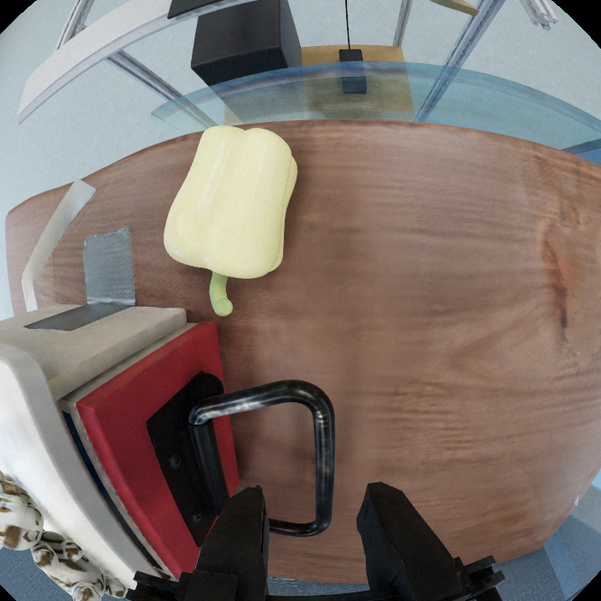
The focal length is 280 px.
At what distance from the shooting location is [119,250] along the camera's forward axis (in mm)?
139

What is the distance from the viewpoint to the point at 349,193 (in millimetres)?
117

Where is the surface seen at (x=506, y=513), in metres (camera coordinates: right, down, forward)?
(0.178, 0.179, 0.139)

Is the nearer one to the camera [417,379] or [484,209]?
[484,209]

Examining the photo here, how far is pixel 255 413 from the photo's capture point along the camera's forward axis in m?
0.146

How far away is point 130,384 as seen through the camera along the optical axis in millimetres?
72

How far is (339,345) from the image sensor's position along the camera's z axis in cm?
13.1

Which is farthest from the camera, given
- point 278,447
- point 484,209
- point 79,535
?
point 278,447

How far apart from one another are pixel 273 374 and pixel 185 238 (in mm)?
83

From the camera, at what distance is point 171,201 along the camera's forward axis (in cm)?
12.9

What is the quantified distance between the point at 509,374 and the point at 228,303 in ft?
0.494

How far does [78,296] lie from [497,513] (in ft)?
1.208

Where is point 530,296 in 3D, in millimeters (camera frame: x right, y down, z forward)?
(121, -3, 111)

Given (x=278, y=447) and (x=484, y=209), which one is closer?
(x=484, y=209)

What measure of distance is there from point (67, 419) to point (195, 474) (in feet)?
0.301

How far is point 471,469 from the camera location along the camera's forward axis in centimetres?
13.4

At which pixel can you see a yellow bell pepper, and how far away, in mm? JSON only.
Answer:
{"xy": [224, 192], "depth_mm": 86}

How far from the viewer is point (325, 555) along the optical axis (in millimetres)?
171
